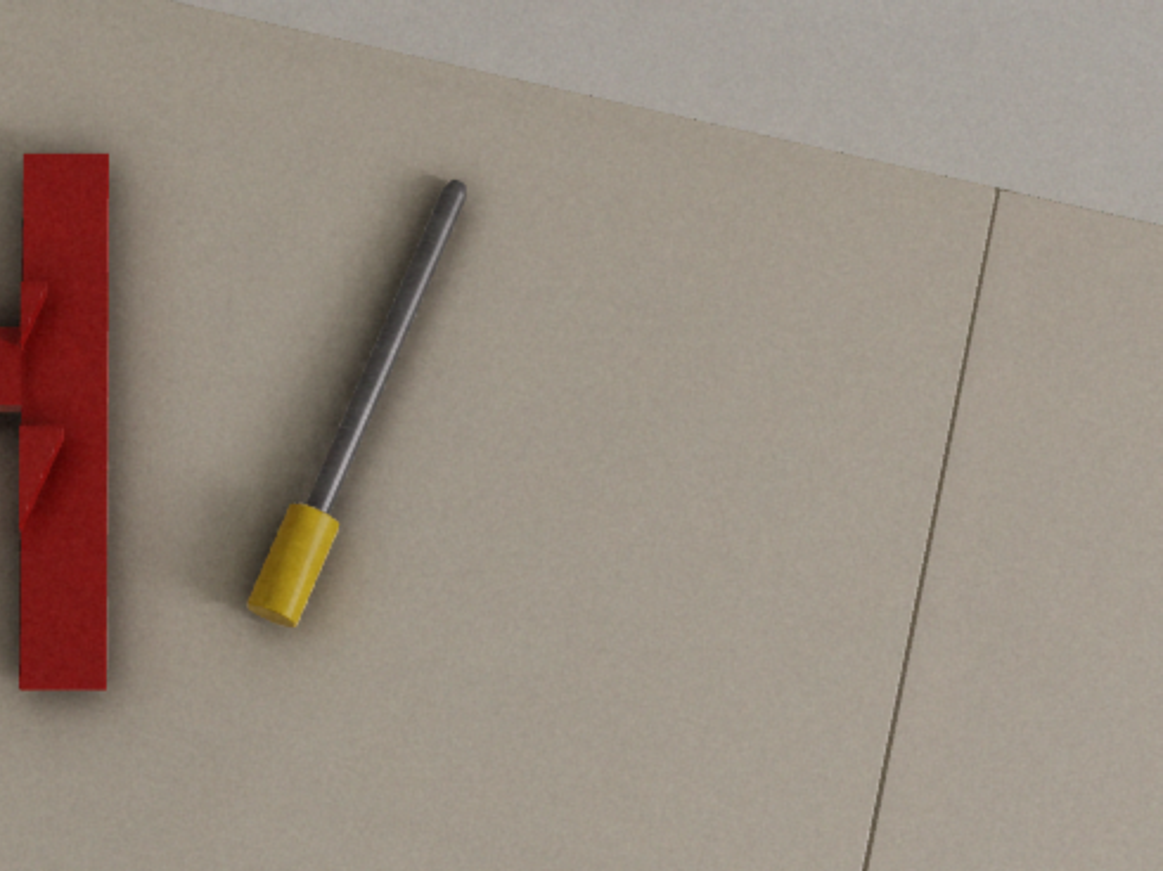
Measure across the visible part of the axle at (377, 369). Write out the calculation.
Real span ≈ 14.9 cm
Edges: (269, 619), (459, 181)
Apparent span = √((459 - 269)² + (619 - 181)²) = 477 px
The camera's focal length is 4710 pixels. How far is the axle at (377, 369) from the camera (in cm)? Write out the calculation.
Distance = focal length · real span / apparent span = 4710 · 14.9 / 477 = 147.1 cm
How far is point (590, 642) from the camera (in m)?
1.427
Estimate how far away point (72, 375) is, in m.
1.418
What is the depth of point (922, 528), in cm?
143.6
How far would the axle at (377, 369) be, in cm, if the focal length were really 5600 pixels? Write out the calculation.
Distance = focal length · real span / apparent span = 5600 · 14.9 / 477 = 174.9 cm
